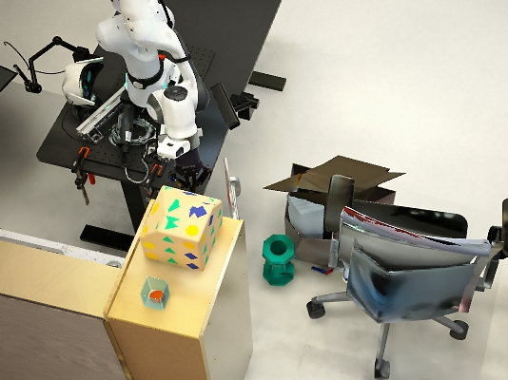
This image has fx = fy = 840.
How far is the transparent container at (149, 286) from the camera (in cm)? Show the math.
True span ≈ 8.7 cm
Opposite edges: (151, 308), (158, 278)
Span in pixels = √((158 - 151)² + (308 - 278)²) = 31 px
Distance = focal length × true span / span in pixels = 840 × 8.7 / 31 = 235.7 cm
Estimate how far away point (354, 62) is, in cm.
420.6
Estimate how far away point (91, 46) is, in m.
4.122
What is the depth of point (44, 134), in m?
3.811
